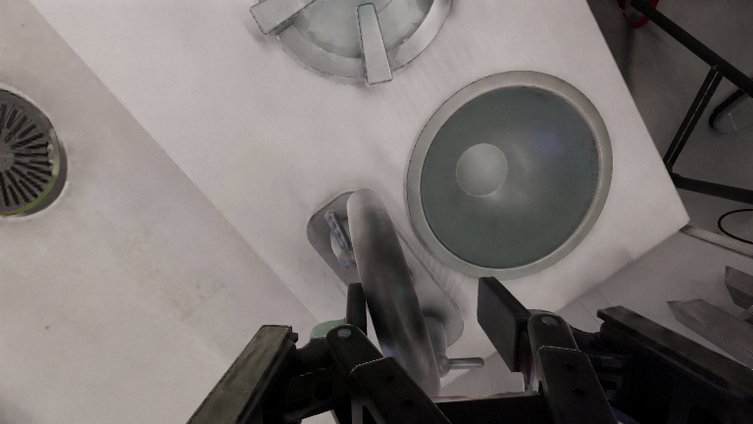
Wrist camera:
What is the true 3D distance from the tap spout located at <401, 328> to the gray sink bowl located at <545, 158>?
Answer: about 265 millimetres
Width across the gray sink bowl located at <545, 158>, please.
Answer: about 164 millimetres
